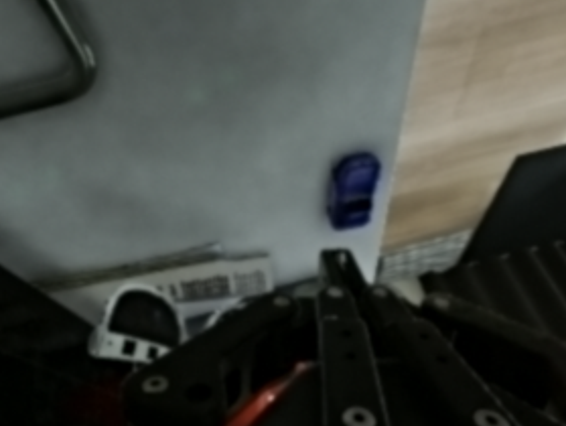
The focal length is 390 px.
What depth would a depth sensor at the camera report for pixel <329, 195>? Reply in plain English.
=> It's about 29.3 cm away.
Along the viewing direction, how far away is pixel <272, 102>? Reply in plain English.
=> About 22.0 cm from the camera.
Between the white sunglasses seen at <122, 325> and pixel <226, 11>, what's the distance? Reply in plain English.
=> Estimated: 15.7 cm.
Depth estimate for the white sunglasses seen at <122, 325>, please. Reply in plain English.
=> 19.2 cm from the camera.
